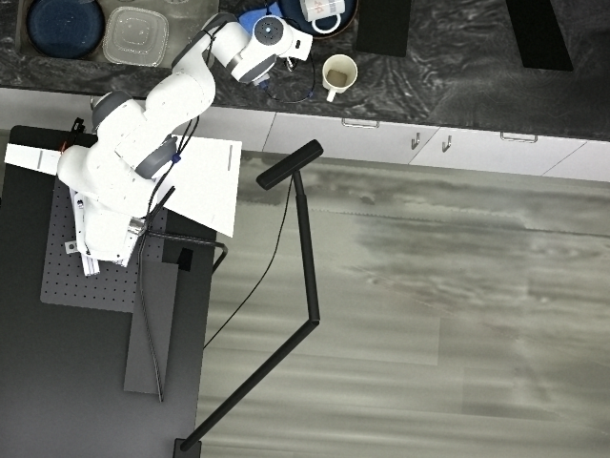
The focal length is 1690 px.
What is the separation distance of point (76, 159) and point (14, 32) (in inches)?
21.91

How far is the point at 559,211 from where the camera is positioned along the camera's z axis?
5372mm

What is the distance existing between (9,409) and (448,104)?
1407mm

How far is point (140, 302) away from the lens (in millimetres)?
4455

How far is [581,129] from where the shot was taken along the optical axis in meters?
4.523

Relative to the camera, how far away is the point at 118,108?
376.4 centimetres

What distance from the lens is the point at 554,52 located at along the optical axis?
454.1 centimetres

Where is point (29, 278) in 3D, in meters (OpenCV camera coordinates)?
(-0.726, 0.129, 4.451)

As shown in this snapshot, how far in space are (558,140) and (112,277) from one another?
130.0 centimetres

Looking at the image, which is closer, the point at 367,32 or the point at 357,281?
the point at 367,32

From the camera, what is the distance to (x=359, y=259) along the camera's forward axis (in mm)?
5292

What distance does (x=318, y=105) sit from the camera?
4.466 metres

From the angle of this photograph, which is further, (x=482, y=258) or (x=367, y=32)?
(x=482, y=258)

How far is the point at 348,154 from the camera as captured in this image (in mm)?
5148

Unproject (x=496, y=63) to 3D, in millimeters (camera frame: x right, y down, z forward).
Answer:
(512, -443, 4526)

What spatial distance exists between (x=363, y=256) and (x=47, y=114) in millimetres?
1101
